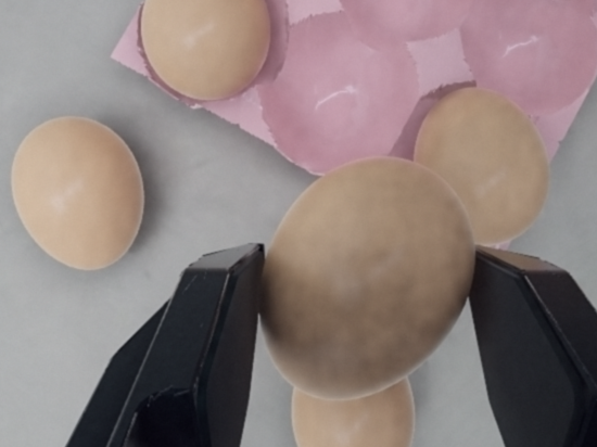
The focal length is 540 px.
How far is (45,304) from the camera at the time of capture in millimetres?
203

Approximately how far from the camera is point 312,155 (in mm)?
189

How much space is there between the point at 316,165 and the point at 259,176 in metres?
0.026

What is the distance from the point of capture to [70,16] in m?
0.210

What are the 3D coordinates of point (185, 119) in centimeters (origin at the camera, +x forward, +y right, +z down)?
(20.4, -4.2, -3.9)

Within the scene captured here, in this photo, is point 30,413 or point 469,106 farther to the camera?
point 30,413

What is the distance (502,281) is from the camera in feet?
0.283

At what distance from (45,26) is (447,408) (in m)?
0.207

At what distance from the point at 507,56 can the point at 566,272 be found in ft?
0.455

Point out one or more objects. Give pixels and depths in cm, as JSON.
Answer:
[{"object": "loose brown egg", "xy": [348, 247], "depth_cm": 8.9}]

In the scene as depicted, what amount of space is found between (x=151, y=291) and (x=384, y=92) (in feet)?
0.364

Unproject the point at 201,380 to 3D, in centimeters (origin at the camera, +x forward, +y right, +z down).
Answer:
(6.4, -1.1, 1.9)

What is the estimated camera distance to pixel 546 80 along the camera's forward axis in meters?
0.190

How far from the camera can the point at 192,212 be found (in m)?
0.201

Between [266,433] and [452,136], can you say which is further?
[266,433]

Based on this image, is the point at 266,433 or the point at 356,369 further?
the point at 266,433

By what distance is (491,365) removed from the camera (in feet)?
0.302

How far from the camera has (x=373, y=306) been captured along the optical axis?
0.088m
